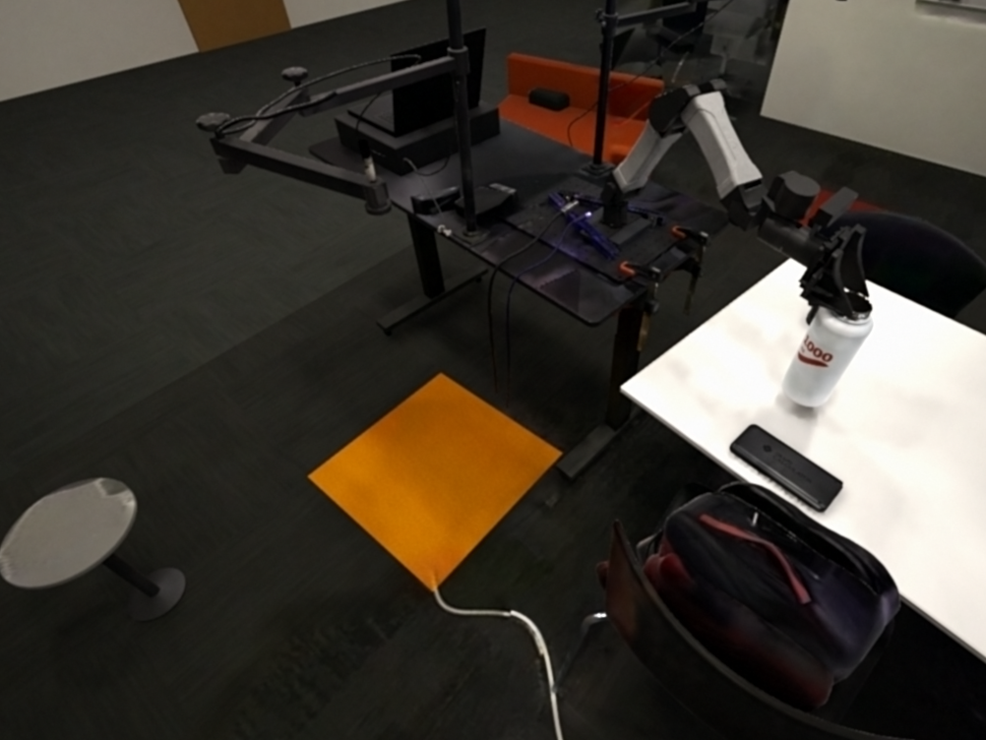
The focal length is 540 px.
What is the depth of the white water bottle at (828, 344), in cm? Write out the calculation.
Actual size: about 23.6 cm
Opposite edges: (793, 400), (861, 294)
Size in pixels = sqrt((861 - 793)^2 + (400 - 294)^2) = 126 px
Depth = focal length * actual size / size in pixels = 540 * 23.6 / 126 = 101.1 cm
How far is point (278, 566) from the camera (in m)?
1.60
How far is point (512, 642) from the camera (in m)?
1.46
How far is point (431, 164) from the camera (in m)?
1.65
